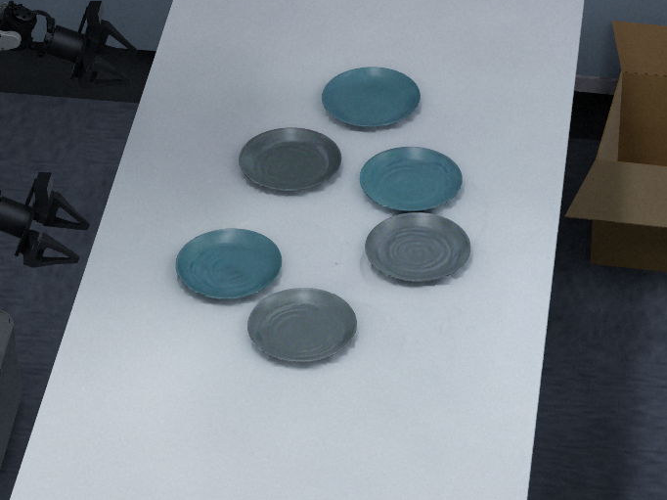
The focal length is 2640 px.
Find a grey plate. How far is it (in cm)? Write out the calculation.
Location: (307, 323)
Edges: (247, 324), (356, 324)
Size in the image = 356 - 247 = 109 px
True size ≈ 18.2 cm
Distance = focal length · true size / size in the image = 2640 · 18.2 / 109 = 440.8 cm
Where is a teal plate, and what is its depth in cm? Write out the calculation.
Location: (216, 272)
Edges: (176, 263), (281, 263)
Size in the image = 281 - 176 = 105 px
True size ≈ 18.0 cm
Distance = focal length · true size / size in the image = 2640 · 18.0 / 105 = 452.6 cm
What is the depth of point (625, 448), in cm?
530.2
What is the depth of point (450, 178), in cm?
473.7
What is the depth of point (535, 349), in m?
4.401
